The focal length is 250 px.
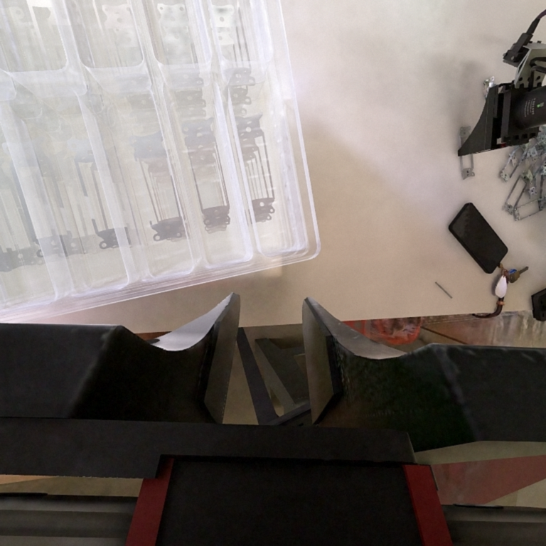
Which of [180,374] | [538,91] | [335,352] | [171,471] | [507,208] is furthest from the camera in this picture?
[507,208]

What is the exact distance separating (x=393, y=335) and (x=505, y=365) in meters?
1.27

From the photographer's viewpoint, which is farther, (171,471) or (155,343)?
(155,343)

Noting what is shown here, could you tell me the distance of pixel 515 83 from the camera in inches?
16.09

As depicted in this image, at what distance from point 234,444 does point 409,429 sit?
33 millimetres

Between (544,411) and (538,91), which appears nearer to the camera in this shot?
(544,411)

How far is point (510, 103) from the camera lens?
41.1 cm

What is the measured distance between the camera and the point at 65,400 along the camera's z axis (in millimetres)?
29

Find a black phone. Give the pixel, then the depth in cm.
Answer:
[470,219], 54.2 cm

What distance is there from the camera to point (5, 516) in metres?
0.03

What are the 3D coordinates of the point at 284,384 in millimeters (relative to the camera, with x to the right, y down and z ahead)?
(43, 404, 906)

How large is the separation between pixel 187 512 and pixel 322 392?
0.258 ft

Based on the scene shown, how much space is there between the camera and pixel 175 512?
0.03 metres

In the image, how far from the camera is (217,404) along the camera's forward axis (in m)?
0.10

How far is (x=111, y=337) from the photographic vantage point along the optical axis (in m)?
0.03

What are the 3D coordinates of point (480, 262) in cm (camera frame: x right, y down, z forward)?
(46.8, -2.3, 56.1)

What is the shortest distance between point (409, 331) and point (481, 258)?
0.70m

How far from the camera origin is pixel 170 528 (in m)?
0.02
